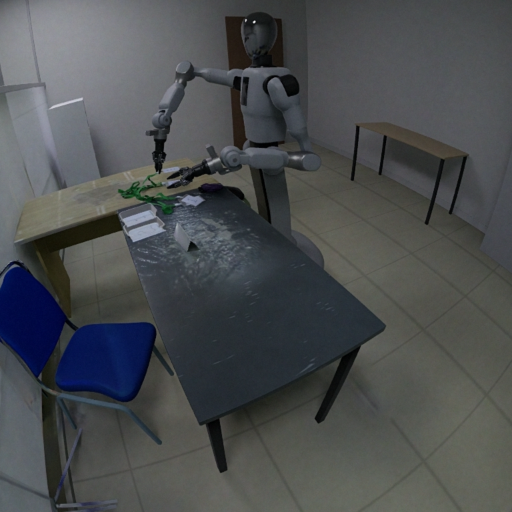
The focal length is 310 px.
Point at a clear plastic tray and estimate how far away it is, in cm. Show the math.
Location: (157, 224)
Opposite edges: (126, 234), (163, 222)
Size in pixels = √((163 - 126)² + (234 - 222)²) = 39 px
Actual size ≈ 17.2 cm
Depth = focal length · actual size / size in pixels = 310 · 17.2 / 39 = 136.7 cm
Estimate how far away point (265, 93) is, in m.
1.228
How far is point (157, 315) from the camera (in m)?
0.922
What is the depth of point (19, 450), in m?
0.753
